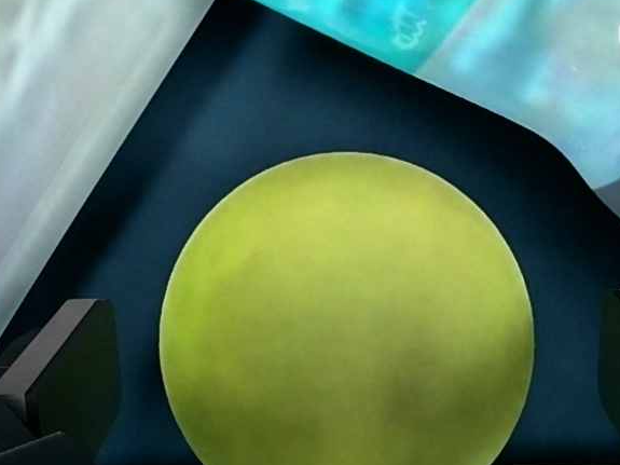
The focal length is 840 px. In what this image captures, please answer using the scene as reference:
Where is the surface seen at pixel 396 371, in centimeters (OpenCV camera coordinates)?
(1.3, 2.0, 12.3)

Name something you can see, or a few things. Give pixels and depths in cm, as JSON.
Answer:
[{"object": "yellow green ball", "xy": [307, 391], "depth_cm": 12.3}]

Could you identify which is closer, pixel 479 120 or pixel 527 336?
pixel 527 336

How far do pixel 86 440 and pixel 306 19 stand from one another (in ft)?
0.243

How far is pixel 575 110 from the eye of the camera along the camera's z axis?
129mm

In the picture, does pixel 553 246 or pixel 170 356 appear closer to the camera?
pixel 170 356

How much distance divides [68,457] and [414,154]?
0.112 metres

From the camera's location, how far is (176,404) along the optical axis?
0.463 feet

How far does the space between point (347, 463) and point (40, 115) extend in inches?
3.05

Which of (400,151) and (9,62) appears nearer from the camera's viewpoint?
(9,62)

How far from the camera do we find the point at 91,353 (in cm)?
13.6

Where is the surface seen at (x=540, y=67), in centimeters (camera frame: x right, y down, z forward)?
(3.5, -2.5, 12.6)

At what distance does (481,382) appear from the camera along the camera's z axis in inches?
5.07

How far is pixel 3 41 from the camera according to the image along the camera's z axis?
0.141 metres

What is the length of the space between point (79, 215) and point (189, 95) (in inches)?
1.45

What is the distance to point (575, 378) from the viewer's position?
0.194 meters

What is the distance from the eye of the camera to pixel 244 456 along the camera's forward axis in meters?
0.131

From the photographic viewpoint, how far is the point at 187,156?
182mm
